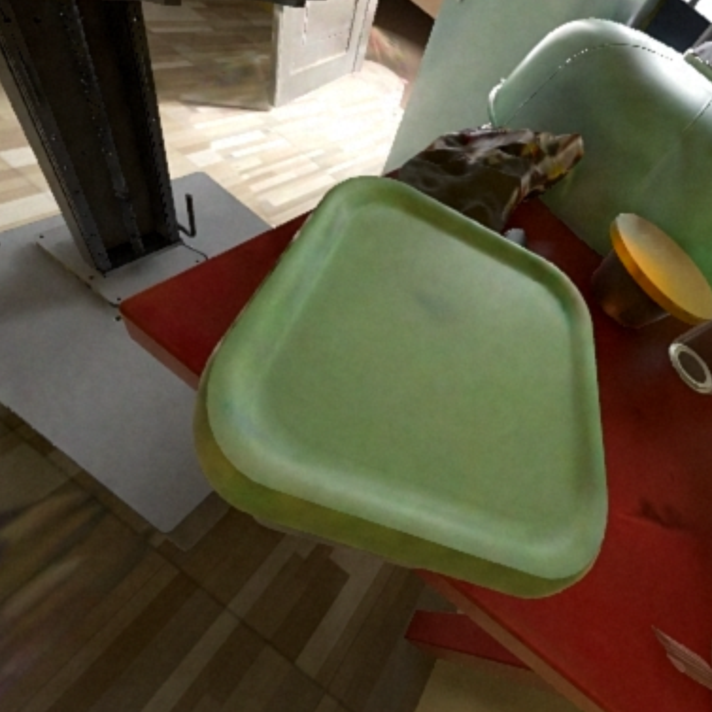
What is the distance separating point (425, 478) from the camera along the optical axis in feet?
0.351

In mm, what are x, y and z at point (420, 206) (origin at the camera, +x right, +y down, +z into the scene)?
(35, -70, 164)

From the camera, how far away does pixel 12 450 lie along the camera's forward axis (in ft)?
3.128

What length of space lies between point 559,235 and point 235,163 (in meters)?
1.414

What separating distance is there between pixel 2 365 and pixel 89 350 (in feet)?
0.308

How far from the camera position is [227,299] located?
25.4 cm

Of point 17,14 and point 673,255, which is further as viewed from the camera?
point 17,14

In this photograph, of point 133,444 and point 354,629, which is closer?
point 133,444

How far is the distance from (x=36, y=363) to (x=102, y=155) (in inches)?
12.76

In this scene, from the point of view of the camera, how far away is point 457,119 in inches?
48.53

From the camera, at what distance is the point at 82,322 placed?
74.7 cm

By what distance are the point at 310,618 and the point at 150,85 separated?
3.226 feet

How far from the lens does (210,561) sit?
0.901m

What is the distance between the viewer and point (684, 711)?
0.179 metres

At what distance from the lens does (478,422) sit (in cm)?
11.9

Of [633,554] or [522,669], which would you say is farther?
[522,669]

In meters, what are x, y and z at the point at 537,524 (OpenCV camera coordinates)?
(0.059, 0.051, 0.105)
